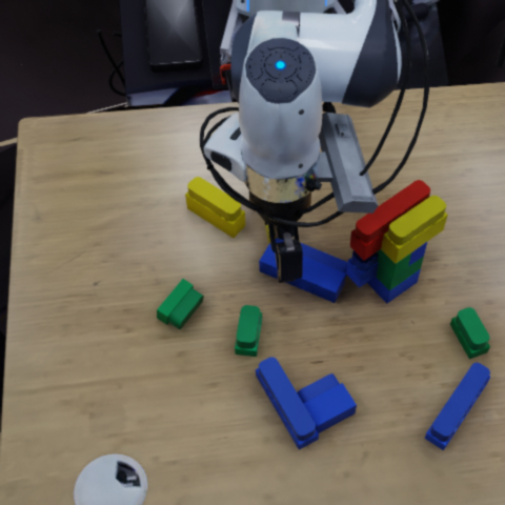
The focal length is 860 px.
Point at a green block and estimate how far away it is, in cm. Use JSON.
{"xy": [247, 320], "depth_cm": 123.2}
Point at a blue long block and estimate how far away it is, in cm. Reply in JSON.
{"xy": [441, 424], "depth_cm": 116.2}
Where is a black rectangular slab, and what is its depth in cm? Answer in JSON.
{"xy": [164, 43], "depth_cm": 161.8}
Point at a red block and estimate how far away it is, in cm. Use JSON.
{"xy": [374, 234], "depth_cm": 117.4}
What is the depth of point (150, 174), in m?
1.41
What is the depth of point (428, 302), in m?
1.31
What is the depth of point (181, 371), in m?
1.23
